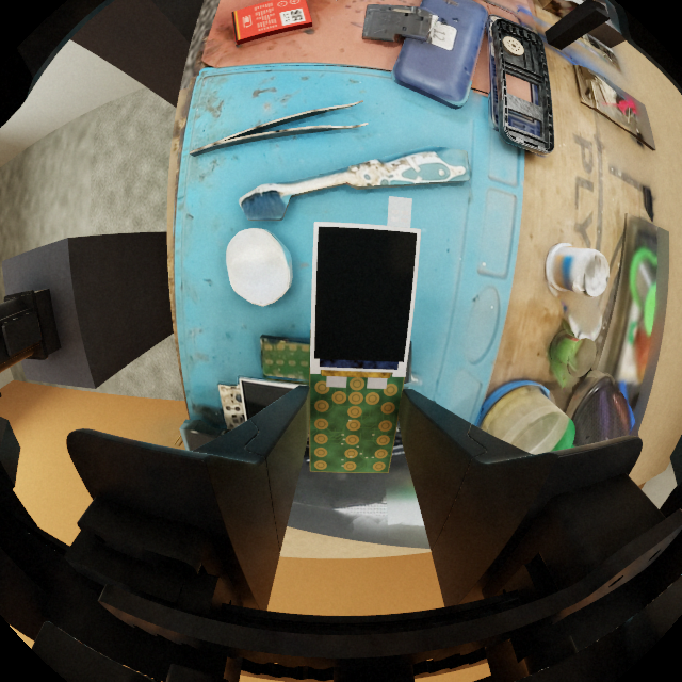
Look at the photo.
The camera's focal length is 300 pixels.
distance from the green circuit board @ (x=369, y=431) to the white cap @ (x=257, y=269) (inches): 4.4
range to the green circuit board @ (x=369, y=431) (inches): 4.3
farther item, the black phone casing @ (x=532, y=66) vs the black screen @ (x=384, y=289): black phone casing
depth of the white cap @ (x=257, y=269) (inches): 6.6
excess range of the spot at (x=131, y=151) relative to the spot at (x=392, y=406) (inches): 26.8
